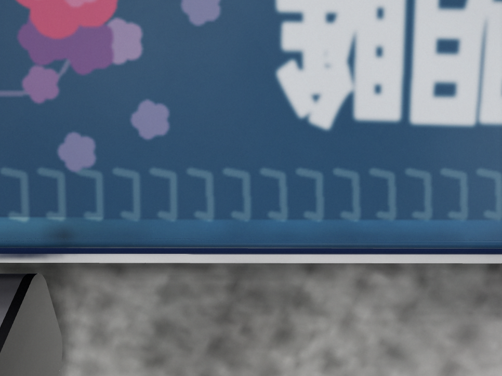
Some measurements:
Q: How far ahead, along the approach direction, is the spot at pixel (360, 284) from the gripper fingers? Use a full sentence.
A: In the pointing direction, the distance still to close between the jaws and the spot at pixel (360, 284) is 0.5 centimetres.
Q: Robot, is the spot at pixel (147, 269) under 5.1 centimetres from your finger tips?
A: Yes.
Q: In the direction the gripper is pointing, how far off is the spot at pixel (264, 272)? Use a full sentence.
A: In the gripper's forward direction, the gap from the tips to the spot at pixel (264, 272) measures 0.6 centimetres.
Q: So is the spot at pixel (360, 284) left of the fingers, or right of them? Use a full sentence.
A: Relative to the end effector, the spot at pixel (360, 284) falls on the right.
